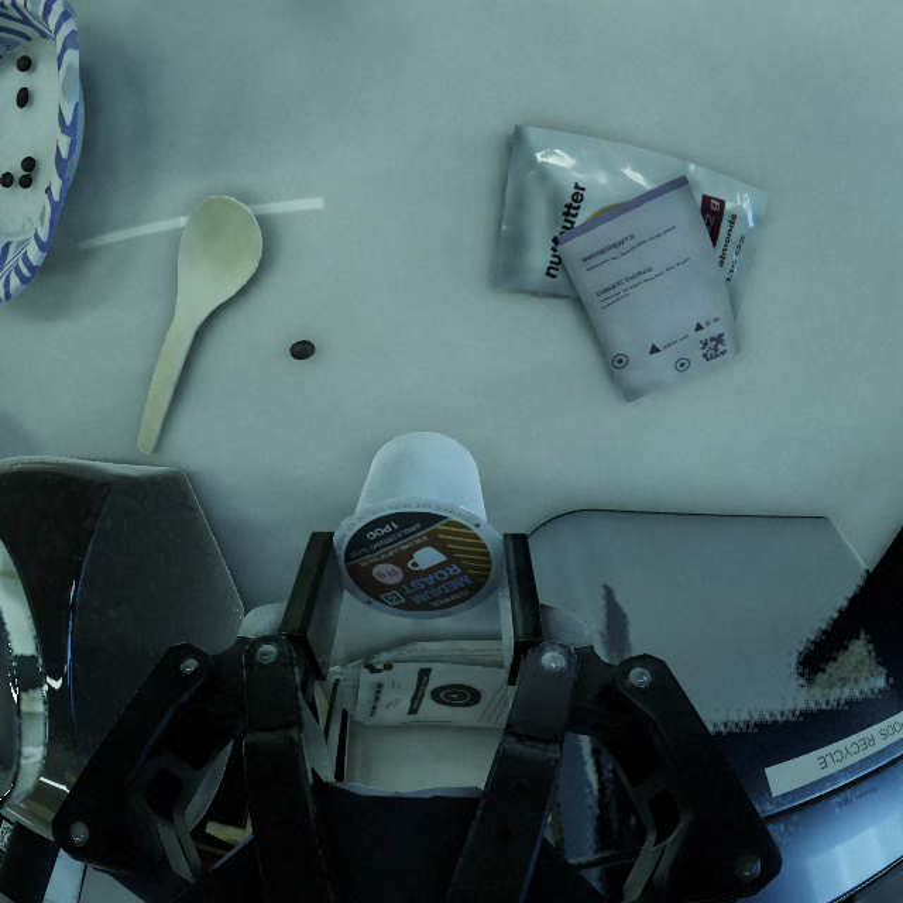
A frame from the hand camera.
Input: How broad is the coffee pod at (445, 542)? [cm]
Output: Roughly 4.5 centimetres
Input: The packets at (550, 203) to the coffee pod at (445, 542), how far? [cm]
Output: Roughly 12.0 centimetres
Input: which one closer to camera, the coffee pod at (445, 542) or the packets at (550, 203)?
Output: The coffee pod
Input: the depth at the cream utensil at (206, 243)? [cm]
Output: Roughly 15.7 centimetres
